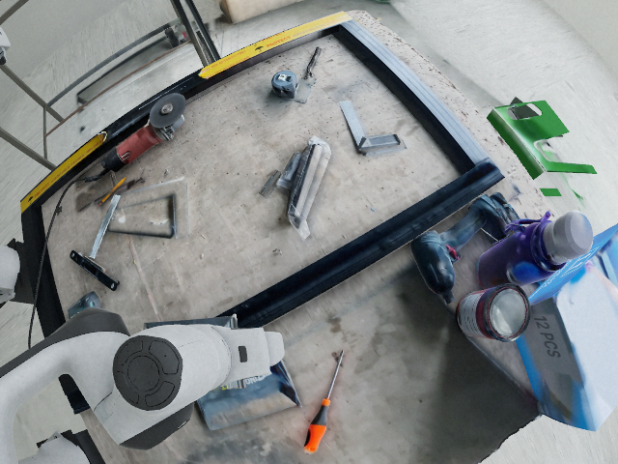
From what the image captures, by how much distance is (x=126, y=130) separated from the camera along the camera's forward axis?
685 millimetres

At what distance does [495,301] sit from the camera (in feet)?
1.427

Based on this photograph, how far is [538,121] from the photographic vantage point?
114.3 cm

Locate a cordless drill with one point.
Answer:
(432, 253)

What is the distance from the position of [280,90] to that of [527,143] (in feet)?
3.782

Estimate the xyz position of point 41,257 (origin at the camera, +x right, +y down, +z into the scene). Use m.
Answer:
(-0.738, 0.071, 0.614)

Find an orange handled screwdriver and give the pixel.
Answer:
(312, 432)

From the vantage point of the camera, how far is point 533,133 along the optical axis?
112.4 centimetres

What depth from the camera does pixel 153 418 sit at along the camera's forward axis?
231mm

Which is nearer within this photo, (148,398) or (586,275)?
(148,398)

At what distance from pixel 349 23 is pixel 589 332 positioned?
3.071 ft

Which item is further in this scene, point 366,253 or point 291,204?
point 291,204

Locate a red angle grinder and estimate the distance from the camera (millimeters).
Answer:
(160, 121), 625 millimeters

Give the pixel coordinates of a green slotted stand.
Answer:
(523, 135)

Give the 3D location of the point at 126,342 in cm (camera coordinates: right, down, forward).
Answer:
(-16.4, 10.0, 23.0)

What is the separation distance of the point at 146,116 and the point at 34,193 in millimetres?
439

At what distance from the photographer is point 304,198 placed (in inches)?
24.04

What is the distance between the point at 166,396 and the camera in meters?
0.216

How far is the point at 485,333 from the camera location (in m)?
0.443

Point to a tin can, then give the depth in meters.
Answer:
[471, 320], 0.479 meters

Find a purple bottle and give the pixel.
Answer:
(539, 244)

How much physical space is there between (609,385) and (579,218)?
0.338 metres
